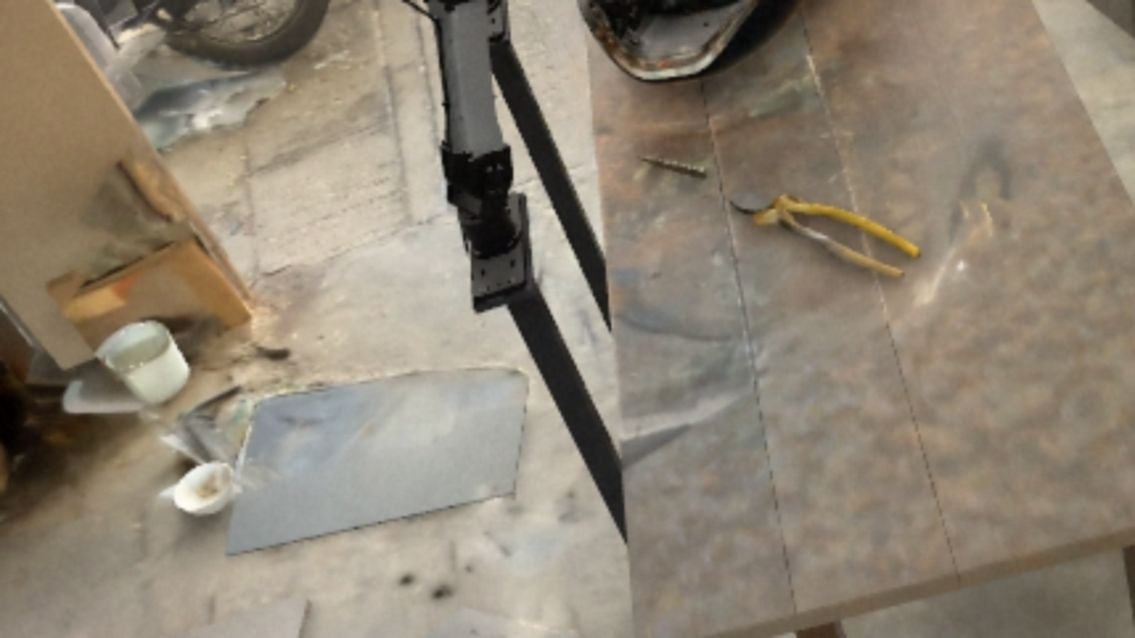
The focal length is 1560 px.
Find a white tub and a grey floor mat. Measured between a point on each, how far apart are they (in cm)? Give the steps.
White tub: pixel (154, 379), depth ≈ 336.9 cm
Grey floor mat: pixel (302, 459), depth ≈ 314.2 cm
Gap in the image plane ≈ 41.0 cm
Depth gap = 336.9 − 314.2 = 22.7 cm
Straight-line distance = √(gap in the image plane² + depth gap²) = √(41.0² + 22.7²) = 46.9 cm
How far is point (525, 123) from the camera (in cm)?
261.9
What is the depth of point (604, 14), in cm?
217.3
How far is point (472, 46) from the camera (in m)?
1.866
